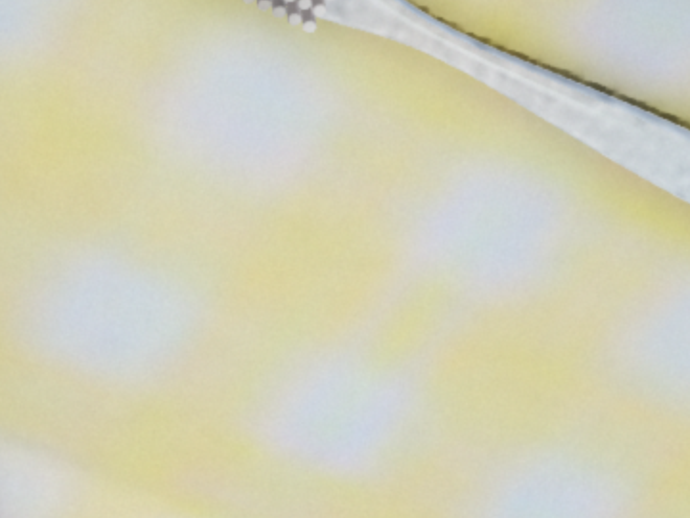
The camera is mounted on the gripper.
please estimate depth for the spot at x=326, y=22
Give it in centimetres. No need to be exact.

Approximately 30 centimetres

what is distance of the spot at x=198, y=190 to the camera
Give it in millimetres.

Approximately 320 millimetres

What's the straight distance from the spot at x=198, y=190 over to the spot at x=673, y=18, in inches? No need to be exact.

Approximately 4 inches

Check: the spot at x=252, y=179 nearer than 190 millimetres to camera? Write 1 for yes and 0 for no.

0

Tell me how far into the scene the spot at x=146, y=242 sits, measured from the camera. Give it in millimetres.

Approximately 326 millimetres

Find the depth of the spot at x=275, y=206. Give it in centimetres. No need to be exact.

Approximately 32 centimetres

